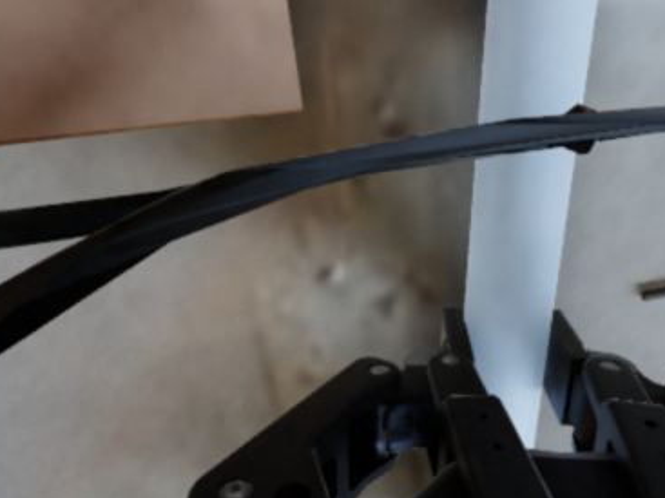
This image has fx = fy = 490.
(1) Estimate the true distance between the surface at (267, 386) and the surface at (421, 109).
Solution: 12 cm
(2) The surface at (163, 484) is further than the surface at (86, 26) by how much?
Solution: 14 cm
(3) How far is the surface at (173, 181) away from the surface at (163, 484)?
Solution: 14 cm
(4) i need the depth for the surface at (421, 109)
Solution: 16 cm
(5) What's the distance between the surface at (571, 415) and the surface at (49, 192)?
Solution: 19 cm
